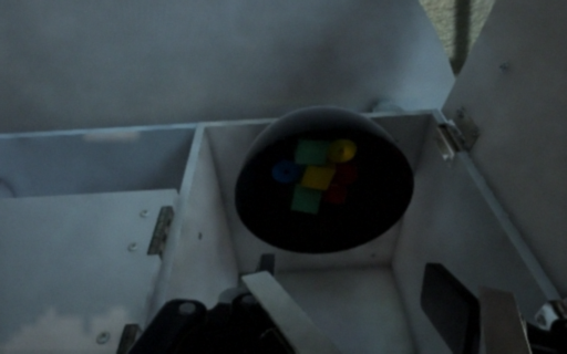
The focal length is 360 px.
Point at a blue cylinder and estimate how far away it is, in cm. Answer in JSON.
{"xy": [288, 170], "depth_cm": 40.2}
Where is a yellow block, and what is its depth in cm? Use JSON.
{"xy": [322, 177], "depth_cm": 38.9}
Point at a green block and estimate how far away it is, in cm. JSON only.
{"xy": [296, 198], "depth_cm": 40.3}
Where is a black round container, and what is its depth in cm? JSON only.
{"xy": [303, 231], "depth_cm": 42.7}
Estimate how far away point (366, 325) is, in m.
0.494
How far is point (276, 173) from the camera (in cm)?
39.8
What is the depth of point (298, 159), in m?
0.371
